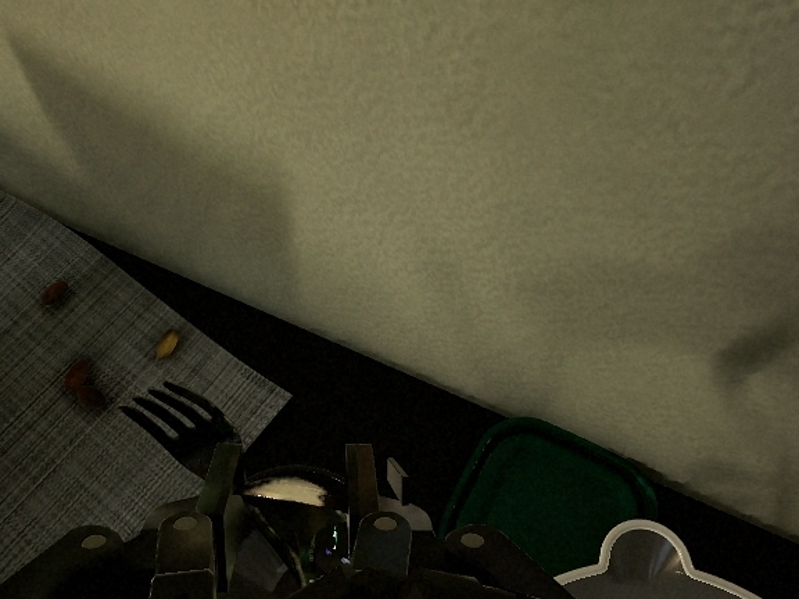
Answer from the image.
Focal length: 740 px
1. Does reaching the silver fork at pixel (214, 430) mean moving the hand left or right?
Left
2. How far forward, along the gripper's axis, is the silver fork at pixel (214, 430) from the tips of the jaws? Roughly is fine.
0.04m
